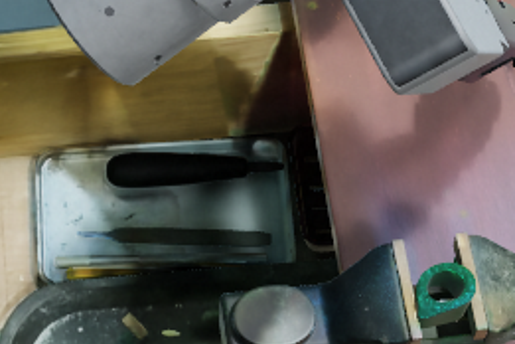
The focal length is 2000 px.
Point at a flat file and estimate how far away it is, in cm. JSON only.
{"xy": [225, 236], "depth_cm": 145.9}
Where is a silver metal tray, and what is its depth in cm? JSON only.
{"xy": [267, 202], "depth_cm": 147.3}
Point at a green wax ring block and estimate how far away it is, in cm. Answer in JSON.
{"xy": [423, 303], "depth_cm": 110.2}
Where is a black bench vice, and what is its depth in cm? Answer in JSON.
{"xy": [289, 331], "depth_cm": 113.2}
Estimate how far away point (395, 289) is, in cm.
112.0
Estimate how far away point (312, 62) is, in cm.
131.6
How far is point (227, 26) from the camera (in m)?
1.378
